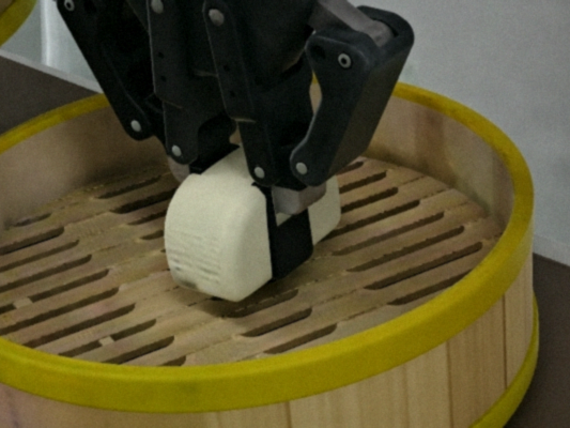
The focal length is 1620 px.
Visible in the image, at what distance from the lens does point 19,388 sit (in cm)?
50.0

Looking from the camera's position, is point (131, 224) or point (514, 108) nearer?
point (131, 224)

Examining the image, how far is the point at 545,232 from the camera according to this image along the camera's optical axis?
1483mm

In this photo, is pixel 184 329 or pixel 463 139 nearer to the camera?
pixel 184 329

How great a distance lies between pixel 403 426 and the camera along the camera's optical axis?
50.7 cm

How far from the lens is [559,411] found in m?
0.55

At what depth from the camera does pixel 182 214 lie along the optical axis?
552mm

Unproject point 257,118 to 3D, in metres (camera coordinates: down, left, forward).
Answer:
(-0.031, 0.009, 0.524)

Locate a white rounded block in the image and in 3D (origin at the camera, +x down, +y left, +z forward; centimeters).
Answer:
(233, 228), at (0.5, 1.7, 53.8)

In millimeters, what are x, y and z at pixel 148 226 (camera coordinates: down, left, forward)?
(5, 53, 629)

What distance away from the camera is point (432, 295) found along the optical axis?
1.863 ft

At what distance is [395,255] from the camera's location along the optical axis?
1.960 ft

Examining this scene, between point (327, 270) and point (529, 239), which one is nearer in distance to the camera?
point (529, 239)

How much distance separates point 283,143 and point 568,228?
96.5 cm

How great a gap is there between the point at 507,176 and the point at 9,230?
0.646 ft

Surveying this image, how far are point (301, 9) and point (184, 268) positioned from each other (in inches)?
4.25

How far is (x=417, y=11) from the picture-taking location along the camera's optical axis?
1.48m

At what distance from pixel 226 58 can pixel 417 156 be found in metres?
0.15
